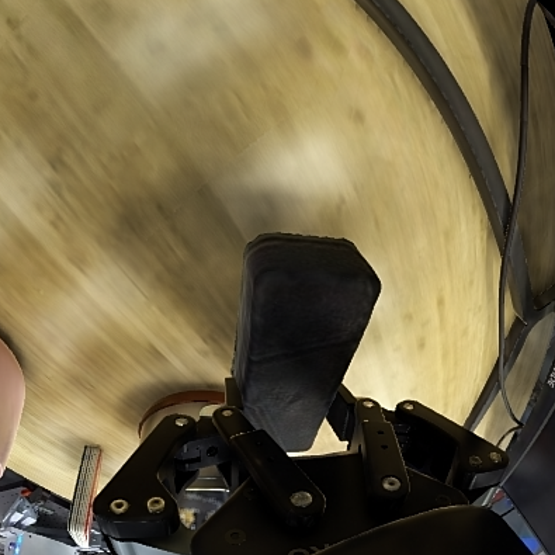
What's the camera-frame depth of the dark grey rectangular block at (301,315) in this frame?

Roughly 11.3 cm.

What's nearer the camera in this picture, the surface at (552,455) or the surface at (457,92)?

The surface at (457,92).

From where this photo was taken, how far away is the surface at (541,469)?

Roughly 24.6 cm.

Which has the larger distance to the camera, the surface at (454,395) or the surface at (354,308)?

The surface at (454,395).

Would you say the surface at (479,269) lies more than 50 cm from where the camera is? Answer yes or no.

No.

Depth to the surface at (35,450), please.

Roughly 24.7 cm.

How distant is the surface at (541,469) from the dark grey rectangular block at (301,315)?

Roughly 42.3 cm.

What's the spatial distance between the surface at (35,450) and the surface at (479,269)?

Roughly 50.0 cm.

